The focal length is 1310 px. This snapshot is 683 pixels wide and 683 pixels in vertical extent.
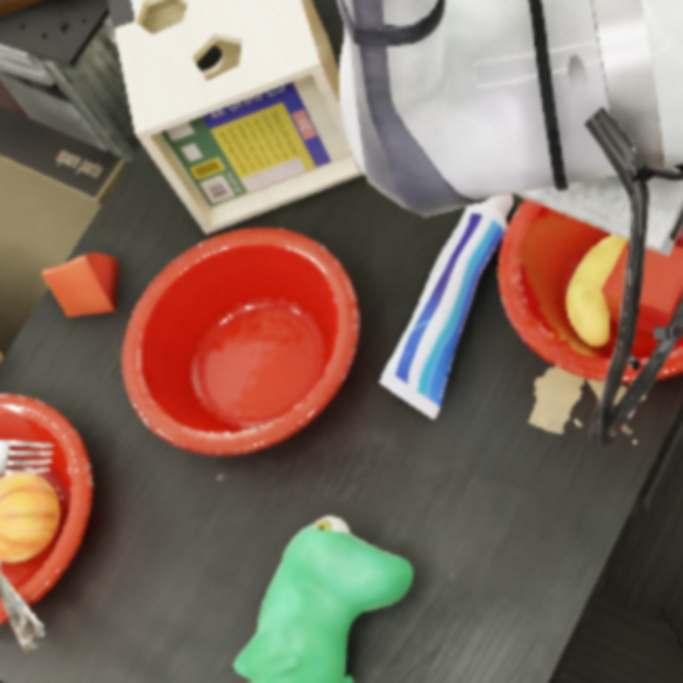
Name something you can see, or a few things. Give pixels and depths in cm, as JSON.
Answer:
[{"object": "red bowl", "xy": [281, 344], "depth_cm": 96.7}, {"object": "wooden shape sorter cube", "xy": [229, 116], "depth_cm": 94.4}, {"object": "toothpaste tube", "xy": [445, 285], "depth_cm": 91.2}, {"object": "green toy", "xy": [309, 608], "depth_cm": 81.6}]

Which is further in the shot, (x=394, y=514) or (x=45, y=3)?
(x=45, y=3)

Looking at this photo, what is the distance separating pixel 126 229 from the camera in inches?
41.74

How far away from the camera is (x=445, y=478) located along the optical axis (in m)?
0.887

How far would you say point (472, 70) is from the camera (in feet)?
1.727

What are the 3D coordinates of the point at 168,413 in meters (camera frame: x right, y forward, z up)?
(-0.121, 0.920, -0.051)

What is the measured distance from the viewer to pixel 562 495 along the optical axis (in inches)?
33.81

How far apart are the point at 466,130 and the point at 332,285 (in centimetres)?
39.5

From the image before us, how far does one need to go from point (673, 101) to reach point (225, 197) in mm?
552

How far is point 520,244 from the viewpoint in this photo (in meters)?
0.893

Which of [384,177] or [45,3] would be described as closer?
[384,177]

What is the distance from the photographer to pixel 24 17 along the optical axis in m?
1.089

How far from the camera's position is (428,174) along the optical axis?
1.795ft

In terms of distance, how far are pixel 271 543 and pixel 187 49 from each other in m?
0.355

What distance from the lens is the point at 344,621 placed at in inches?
32.37

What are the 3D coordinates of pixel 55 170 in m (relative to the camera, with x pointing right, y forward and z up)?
(-0.265, 1.208, 0.158)

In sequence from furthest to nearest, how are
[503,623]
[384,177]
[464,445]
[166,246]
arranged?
[166,246] > [464,445] > [503,623] > [384,177]

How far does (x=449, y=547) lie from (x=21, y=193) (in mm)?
626
